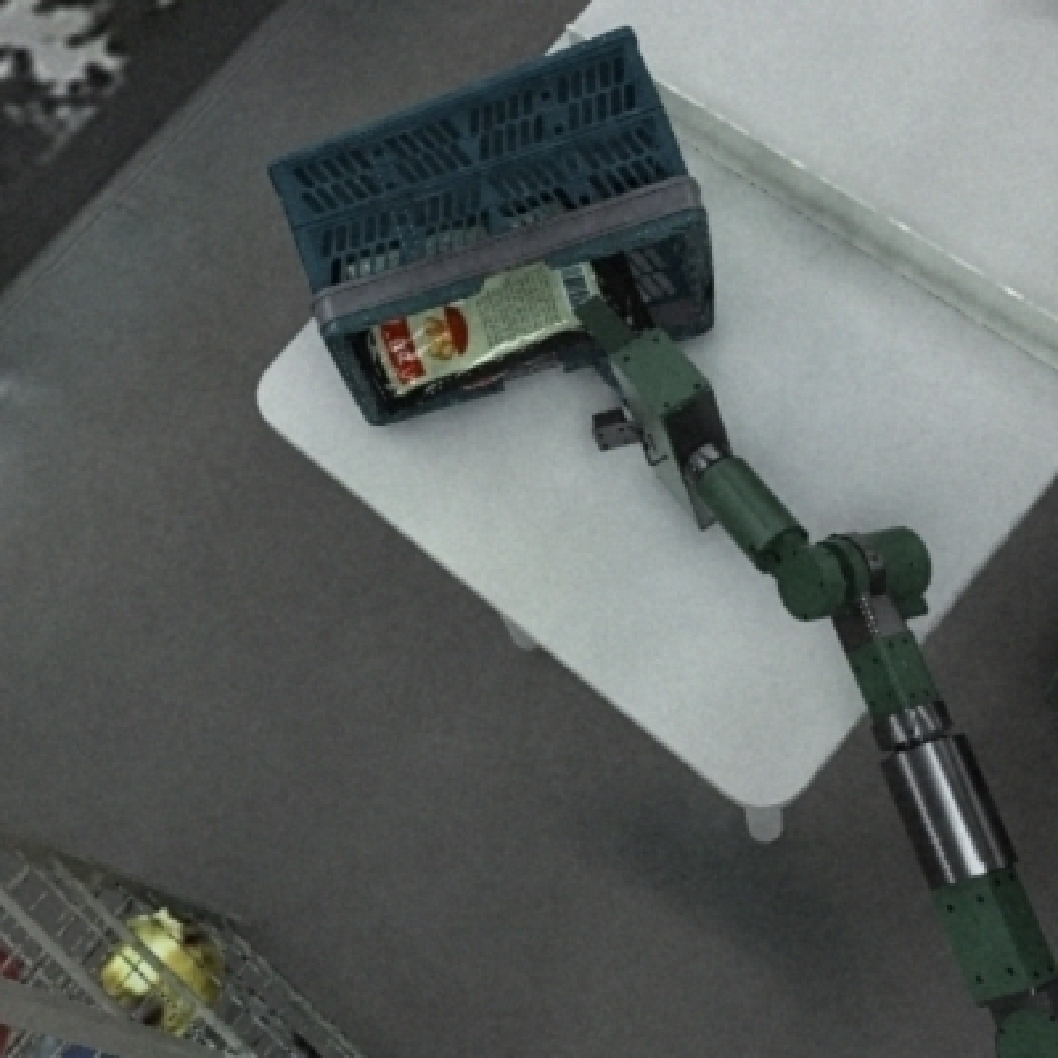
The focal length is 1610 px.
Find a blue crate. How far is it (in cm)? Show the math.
Pixel: (546, 128)
Edge pixels: (312, 313), (687, 170)
Apparent size = √((687 − 312)² + (313 − 170)²) = 401 px
Actual size ≈ 29.2 cm
Depth = focal length × actual size / apparent size = 1610 × 29.2 / 401 = 117.2 cm
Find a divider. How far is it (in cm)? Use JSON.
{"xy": [815, 191], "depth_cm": 133.0}
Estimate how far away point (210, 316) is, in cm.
237.6
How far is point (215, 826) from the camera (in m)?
2.10
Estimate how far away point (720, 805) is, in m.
1.96
